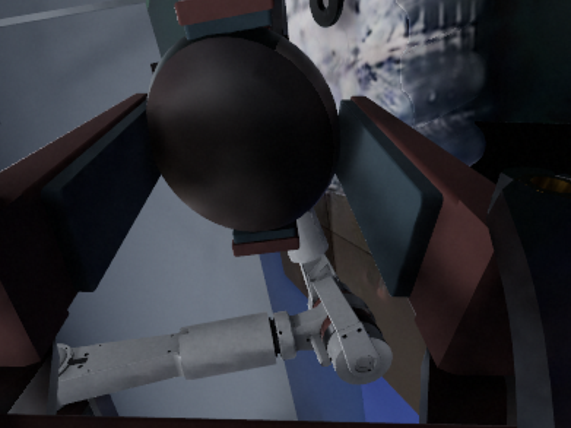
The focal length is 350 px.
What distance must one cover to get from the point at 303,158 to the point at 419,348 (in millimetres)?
1329

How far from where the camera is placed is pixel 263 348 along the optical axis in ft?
1.337

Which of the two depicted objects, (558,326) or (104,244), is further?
(104,244)

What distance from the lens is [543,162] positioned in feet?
2.679

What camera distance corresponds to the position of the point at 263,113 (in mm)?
83

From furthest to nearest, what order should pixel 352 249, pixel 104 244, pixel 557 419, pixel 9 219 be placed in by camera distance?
pixel 352 249
pixel 104 244
pixel 9 219
pixel 557 419

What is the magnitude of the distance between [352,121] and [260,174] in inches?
1.01

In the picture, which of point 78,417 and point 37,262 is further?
point 37,262

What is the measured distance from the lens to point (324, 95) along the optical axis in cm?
8.8

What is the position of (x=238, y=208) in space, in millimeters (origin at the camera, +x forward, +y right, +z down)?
(95, -14, -1)

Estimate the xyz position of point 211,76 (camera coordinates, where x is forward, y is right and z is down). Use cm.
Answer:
(7.8, -1.7, -3.0)

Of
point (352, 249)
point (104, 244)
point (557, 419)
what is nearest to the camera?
point (557, 419)

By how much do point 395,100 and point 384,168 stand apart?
373mm

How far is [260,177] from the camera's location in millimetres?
91

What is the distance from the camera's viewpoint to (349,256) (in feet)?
4.968

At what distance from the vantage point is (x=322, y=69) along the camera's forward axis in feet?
1.670

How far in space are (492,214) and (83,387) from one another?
0.481 m

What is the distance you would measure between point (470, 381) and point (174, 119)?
7.6cm

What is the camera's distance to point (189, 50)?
7.8 centimetres

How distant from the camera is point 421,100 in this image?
1.284 feet

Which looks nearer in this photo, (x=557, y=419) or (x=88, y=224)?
(x=557, y=419)

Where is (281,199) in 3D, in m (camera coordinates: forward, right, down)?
(0.094, -0.002, -0.004)

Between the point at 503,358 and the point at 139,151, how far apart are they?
0.254 ft
